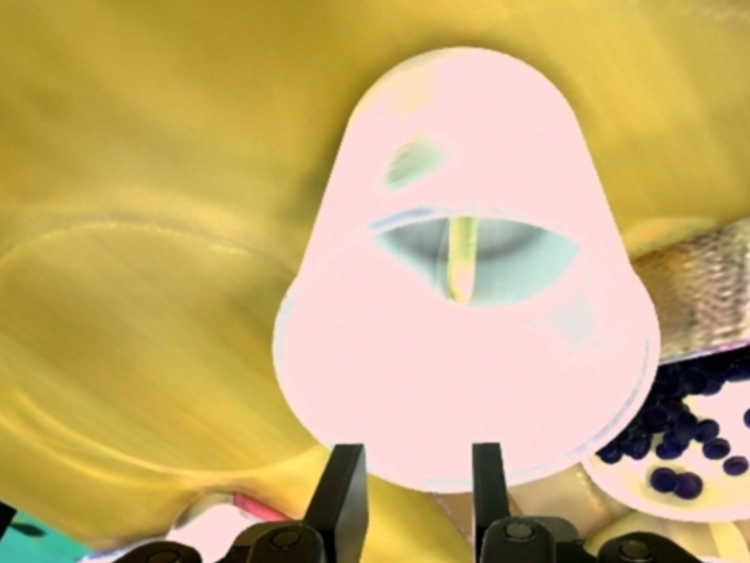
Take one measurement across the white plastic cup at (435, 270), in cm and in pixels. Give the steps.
True span ≈ 15.4 cm
Opposite edges: (363, 95), (523, 482)
Span in pixels = √((523 - 363)² + (482 - 95)²) = 419 px
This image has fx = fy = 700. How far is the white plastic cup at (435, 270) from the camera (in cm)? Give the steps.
Depth = focal length · true span / span in pixels = 700 · 15.4 / 419 = 25.7 cm
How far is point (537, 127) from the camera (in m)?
0.23
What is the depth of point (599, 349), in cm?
25.3
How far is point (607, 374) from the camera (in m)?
0.24
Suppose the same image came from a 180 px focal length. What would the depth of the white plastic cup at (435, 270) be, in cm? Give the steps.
Depth = focal length · true span / span in pixels = 180 · 15.4 / 419 = 6.6 cm
